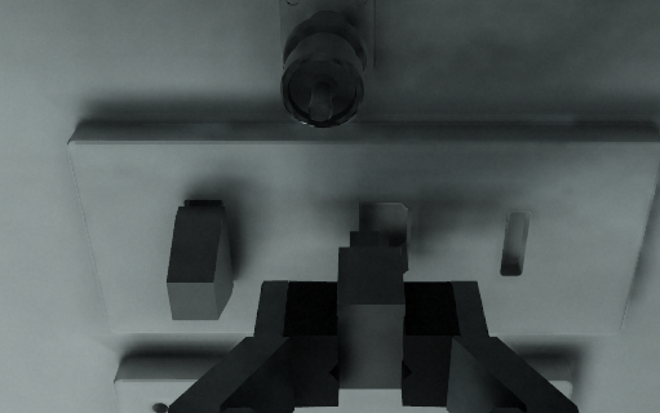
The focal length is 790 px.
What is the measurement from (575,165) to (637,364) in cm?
6.8

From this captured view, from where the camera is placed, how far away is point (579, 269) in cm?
16.8

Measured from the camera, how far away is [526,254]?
0.547ft

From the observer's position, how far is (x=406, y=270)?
0.171 metres

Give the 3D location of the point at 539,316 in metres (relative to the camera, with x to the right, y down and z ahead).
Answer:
(0.047, 0.025, 0.176)

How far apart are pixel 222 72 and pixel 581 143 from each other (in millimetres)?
71

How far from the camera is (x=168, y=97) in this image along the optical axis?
15.7cm

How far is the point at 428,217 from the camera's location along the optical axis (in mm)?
162

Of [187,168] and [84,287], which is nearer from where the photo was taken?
[187,168]

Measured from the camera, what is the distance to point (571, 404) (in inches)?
4.72

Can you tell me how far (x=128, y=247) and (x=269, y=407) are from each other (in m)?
0.052

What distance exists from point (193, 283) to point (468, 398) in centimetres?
5.5

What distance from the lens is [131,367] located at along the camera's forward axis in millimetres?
194

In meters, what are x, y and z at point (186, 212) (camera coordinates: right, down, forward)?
(-0.029, 0.001, 0.159)

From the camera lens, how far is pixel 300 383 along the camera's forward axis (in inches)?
5.62

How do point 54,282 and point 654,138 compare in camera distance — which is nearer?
point 654,138

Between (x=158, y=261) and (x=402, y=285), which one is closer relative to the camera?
(x=402, y=285)
